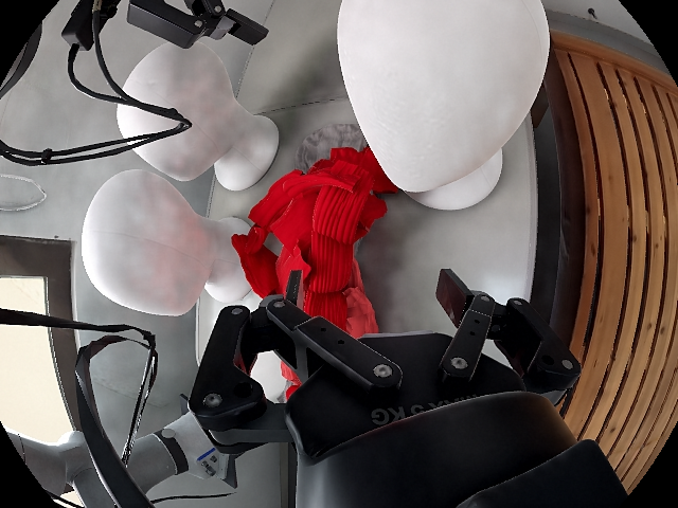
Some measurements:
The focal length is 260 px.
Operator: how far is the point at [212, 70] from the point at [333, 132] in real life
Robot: Measured in 3D, the distance from the point at [333, 132] to the point at [212, 70] is 212 mm.
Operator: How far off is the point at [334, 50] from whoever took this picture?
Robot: The image puts the point at [334, 50] at a depth of 408 mm.
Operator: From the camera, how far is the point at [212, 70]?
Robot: The z-distance from the camera to the point at [212, 70] is 255 mm.
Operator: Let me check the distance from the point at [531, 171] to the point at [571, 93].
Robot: The point at [531, 171] and the point at [571, 93] are 448 mm apart.
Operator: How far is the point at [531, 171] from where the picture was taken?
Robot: In this image, the depth of the point at [531, 171] is roughly 277 mm.
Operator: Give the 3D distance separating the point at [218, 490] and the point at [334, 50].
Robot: In the real scene, the point at [218, 490] and the point at [334, 50] are separated by 1573 mm, point to point.
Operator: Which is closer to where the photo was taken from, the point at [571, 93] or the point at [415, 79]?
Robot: Of the point at [571, 93] and the point at [415, 79], nearest the camera position is the point at [415, 79].
